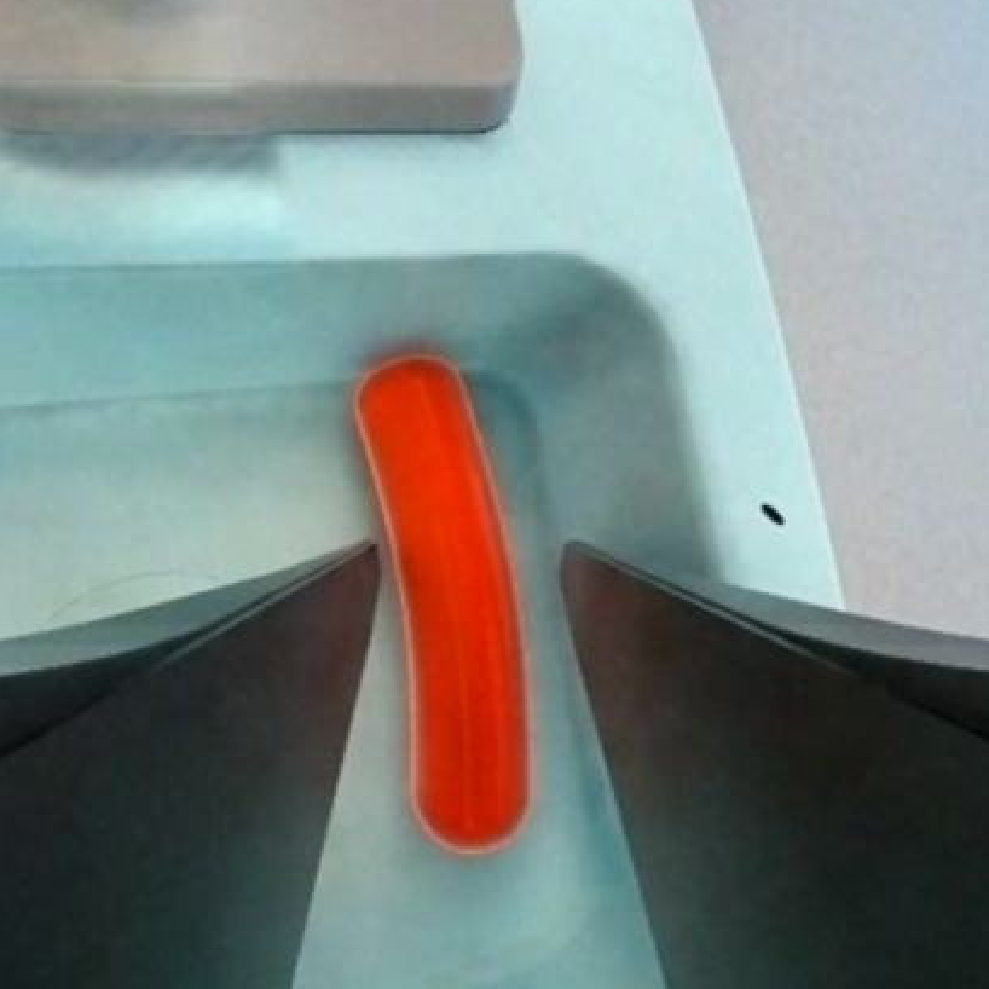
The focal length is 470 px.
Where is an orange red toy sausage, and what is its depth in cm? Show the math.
Position in the image: (453, 796)
Edges: (415, 355), (488, 851)
Size in pixels = sqrt((488 - 415)^2 + (851 - 355)^2) = 501 px
Real size ≈ 10.2 cm
Depth = focal length * real size / size in pixels = 470 * 10.2 / 501 = 9.6 cm
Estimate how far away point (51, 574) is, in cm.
10.7
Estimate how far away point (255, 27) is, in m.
0.063
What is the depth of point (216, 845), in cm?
3.9
